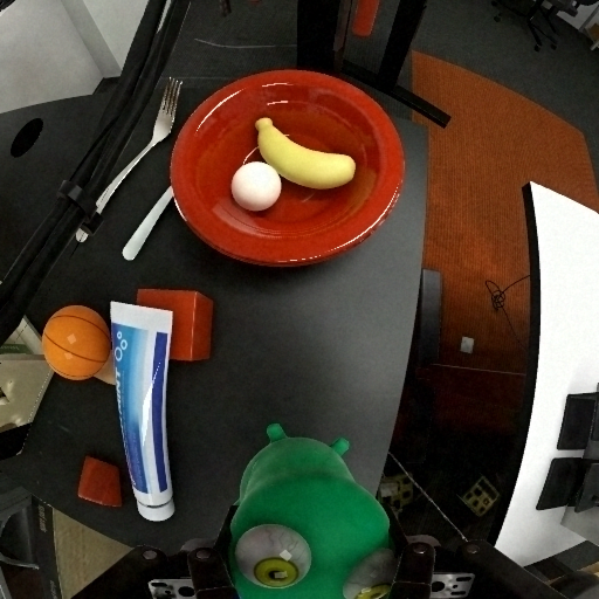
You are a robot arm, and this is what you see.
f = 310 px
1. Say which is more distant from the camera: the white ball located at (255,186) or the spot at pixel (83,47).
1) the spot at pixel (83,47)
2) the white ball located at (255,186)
1)
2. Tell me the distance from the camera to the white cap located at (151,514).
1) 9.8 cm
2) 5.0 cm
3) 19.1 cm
3)
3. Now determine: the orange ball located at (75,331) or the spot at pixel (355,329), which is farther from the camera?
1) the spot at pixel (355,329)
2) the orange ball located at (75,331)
1)
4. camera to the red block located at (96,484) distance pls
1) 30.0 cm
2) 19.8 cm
2)
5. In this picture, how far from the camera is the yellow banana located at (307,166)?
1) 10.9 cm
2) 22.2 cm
2)
